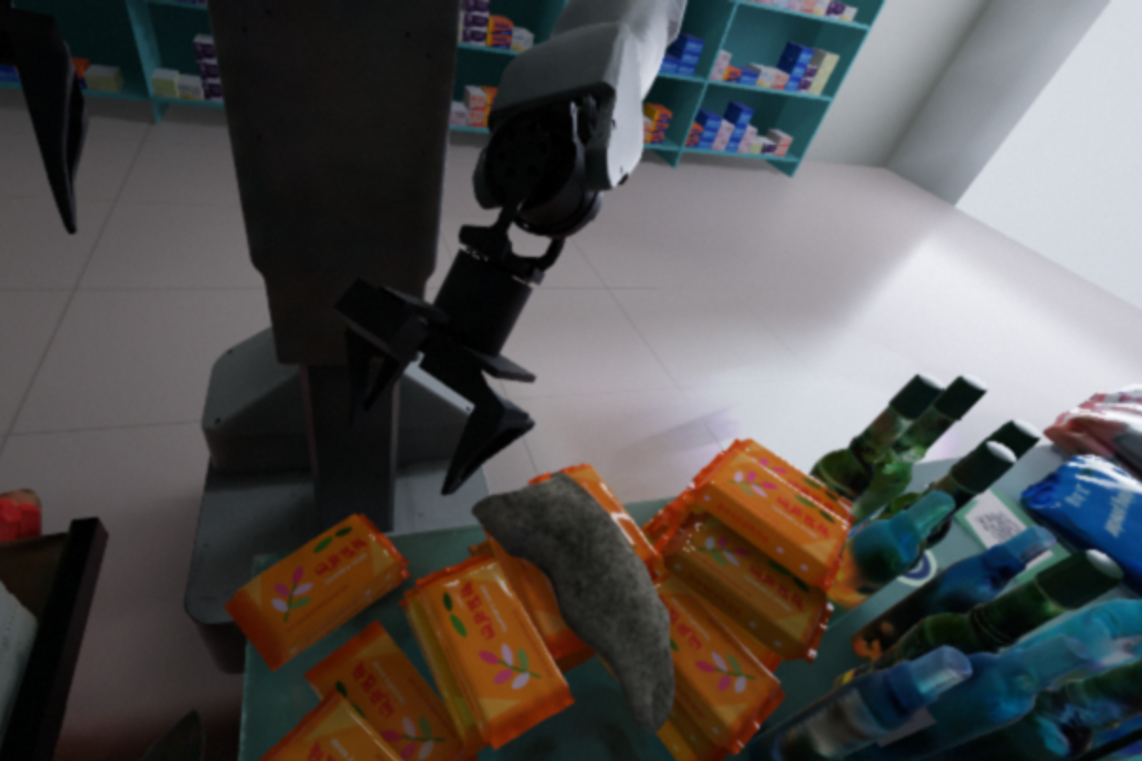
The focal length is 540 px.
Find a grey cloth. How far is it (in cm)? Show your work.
Location: (592, 565)
Opposite edges: (563, 619), (641, 559)
Size in pixels = sqrt((641 - 563)^2 + (619 - 559)^2) = 98 px
Actual size ≈ 7.5 cm
Depth = focal length * actual size / size in pixels = 540 * 7.5 / 98 = 41.3 cm
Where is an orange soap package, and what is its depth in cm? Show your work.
Location: (324, 588)
Opposite edges: (291, 553), (342, 619)
Size in pixels = sqrt((342 - 291)^2 + (619 - 553)^2) = 83 px
Actual size ≈ 6.7 cm
Depth = focal length * actual size / size in pixels = 540 * 6.7 / 83 = 43.6 cm
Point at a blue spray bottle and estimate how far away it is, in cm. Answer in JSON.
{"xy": [781, 746], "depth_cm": 40.1}
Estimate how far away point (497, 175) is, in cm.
32.5
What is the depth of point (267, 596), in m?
0.408
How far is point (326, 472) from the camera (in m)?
0.790
